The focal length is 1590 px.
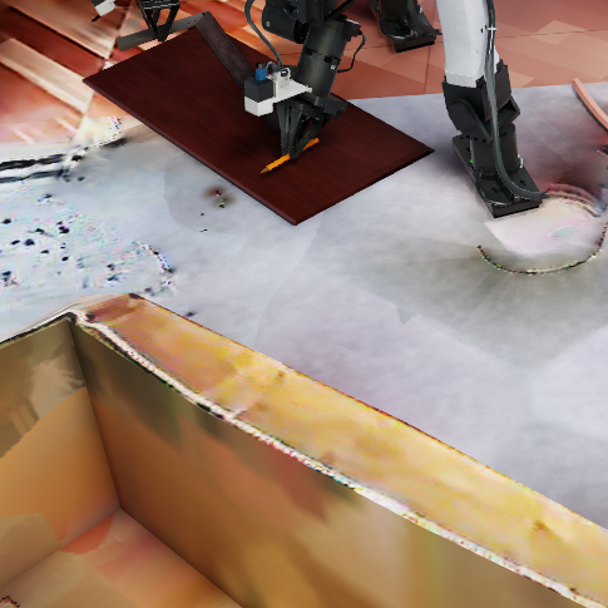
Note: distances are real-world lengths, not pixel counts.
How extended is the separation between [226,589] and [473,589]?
0.389 metres

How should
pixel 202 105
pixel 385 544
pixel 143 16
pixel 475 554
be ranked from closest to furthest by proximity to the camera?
1. pixel 475 554
2. pixel 385 544
3. pixel 202 105
4. pixel 143 16

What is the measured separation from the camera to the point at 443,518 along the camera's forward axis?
1.317 metres

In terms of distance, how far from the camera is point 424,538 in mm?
1311

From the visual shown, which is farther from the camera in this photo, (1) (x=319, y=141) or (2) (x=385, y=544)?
(1) (x=319, y=141)

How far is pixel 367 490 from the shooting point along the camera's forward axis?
1.352m

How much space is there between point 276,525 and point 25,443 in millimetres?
316

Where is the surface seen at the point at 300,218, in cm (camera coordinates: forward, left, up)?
(217.8, 0.5, 11.7)

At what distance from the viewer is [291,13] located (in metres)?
2.199

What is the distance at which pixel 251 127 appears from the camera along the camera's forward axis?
94.18 inches

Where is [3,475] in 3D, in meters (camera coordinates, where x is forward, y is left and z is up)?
(1.635, 0.310, -0.177)

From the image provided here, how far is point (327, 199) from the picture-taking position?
220.5cm

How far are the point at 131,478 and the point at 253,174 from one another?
713 mm

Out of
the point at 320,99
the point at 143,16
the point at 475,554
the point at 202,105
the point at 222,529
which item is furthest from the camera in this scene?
the point at 143,16

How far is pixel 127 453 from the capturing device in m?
1.664

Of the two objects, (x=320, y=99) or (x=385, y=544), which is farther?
(x=320, y=99)

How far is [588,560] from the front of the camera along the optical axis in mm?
1271

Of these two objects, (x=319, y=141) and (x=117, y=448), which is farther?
(x=319, y=141)

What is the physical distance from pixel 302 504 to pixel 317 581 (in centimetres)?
8.9

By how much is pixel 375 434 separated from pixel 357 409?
51 millimetres

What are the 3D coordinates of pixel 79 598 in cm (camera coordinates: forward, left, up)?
(164.5, 23.3, -30.5)

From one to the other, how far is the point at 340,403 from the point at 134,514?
0.337 metres

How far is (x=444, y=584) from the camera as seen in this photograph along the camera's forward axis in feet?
4.343
